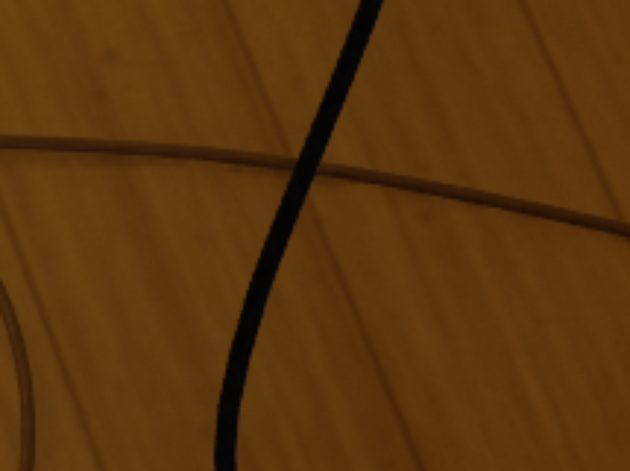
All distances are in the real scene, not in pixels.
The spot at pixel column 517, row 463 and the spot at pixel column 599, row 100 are 0.7 feet apart.
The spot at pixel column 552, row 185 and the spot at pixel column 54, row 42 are 0.8 feet apart.
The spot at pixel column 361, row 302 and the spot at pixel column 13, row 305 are 0.5 feet apart.
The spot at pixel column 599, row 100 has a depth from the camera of 9.3 feet.
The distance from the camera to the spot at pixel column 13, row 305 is 8.9 feet.
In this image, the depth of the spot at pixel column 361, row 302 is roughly 9.0 feet.
